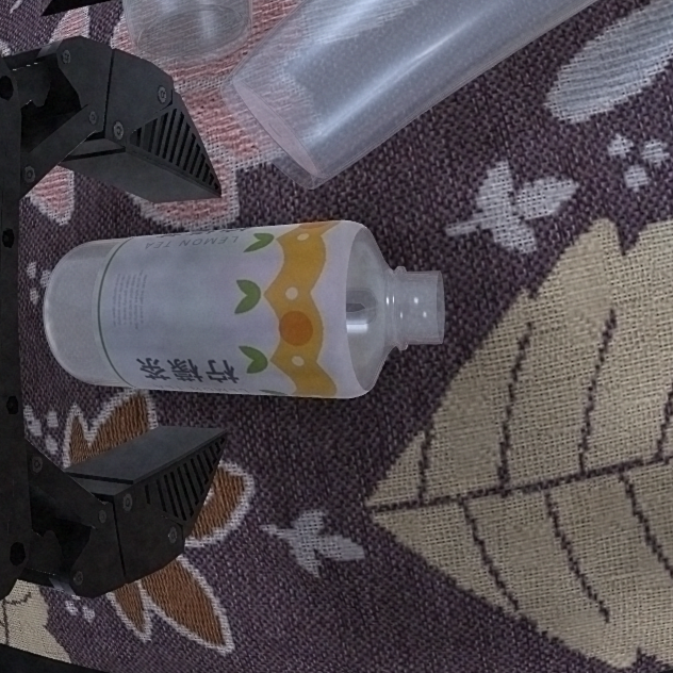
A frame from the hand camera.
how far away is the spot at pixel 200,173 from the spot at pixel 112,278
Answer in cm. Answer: 5.6 cm
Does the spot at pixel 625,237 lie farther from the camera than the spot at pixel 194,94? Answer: No
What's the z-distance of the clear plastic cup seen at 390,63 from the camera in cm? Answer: 17.0 cm
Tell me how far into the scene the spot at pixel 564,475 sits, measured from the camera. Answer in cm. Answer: 21.8 cm
